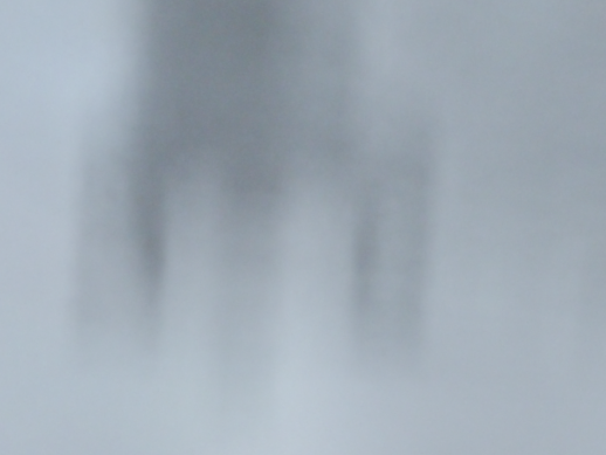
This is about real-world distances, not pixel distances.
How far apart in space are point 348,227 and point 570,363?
0.122 metres

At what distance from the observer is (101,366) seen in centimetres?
22.2

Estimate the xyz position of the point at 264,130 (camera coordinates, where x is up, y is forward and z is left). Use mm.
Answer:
(45, 222, 18)

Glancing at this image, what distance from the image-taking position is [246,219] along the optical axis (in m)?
0.224

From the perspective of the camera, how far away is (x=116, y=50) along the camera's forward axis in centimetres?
21.3

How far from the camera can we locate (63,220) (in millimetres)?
216

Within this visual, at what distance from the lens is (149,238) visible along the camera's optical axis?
0.722 feet

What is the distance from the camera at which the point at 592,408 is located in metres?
0.244

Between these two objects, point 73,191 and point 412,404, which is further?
point 412,404

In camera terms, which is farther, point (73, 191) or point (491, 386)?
point (491, 386)

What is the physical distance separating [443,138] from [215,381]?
0.510 feet

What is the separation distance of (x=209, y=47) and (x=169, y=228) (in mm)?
86

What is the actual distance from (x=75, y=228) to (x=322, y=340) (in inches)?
4.99

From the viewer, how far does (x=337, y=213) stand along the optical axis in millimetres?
227

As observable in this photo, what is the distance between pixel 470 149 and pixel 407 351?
3.88 inches

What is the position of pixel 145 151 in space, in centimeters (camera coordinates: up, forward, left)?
(3.5, 21.7, 7.3)

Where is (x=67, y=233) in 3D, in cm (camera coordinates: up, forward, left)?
(-0.3, 21.7, 11.0)

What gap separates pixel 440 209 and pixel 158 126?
0.447 ft

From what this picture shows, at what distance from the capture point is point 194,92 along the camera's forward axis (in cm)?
21.8

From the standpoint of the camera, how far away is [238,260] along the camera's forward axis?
224 mm
